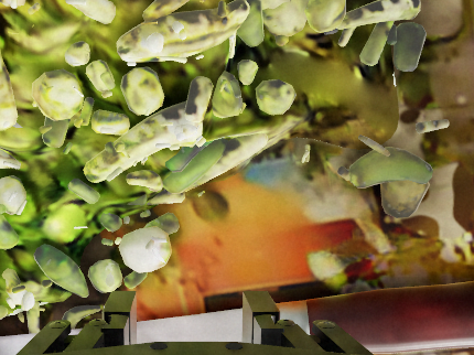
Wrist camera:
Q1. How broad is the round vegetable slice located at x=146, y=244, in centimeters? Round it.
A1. About 3 centimeters, judging by the image.

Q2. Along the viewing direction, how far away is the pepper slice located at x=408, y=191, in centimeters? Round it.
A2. 30 centimeters.

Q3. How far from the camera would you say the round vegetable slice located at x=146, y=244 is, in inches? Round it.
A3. Somewhere near 12 inches.

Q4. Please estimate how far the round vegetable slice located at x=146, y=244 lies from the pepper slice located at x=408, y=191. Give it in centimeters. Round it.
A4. I'd say 13 centimeters.

